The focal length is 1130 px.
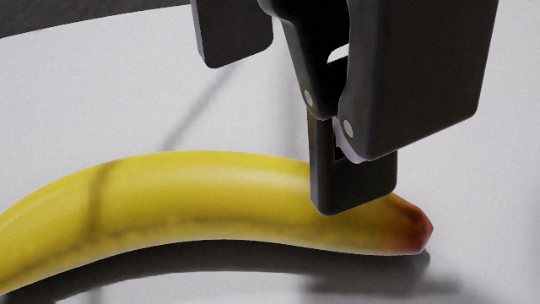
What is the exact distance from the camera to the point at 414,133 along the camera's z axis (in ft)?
0.75

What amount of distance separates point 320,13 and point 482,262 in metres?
0.22

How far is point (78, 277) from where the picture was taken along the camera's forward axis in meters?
0.44

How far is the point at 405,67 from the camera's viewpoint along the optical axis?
0.21 metres

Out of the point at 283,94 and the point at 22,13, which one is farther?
the point at 22,13

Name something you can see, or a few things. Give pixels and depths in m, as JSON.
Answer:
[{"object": "yellow banana", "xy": [197, 192], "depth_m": 0.422}]

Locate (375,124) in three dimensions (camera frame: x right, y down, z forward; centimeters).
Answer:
(2.1, -0.5, 22.1)

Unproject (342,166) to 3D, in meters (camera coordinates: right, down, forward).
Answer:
(0.017, 0.004, 0.270)

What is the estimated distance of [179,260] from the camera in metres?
0.44

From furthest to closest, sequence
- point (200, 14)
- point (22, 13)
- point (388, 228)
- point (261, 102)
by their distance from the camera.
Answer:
1. point (22, 13)
2. point (261, 102)
3. point (388, 228)
4. point (200, 14)

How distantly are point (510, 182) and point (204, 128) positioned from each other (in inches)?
5.23

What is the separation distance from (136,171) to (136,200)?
0.039 feet

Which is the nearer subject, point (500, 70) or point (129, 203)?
point (129, 203)

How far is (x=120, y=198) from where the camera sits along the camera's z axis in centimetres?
42.2

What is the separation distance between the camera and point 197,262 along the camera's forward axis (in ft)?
1.45

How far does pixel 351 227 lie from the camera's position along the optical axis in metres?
0.42

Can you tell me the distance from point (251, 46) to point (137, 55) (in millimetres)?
212

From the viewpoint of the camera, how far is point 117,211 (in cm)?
42.1
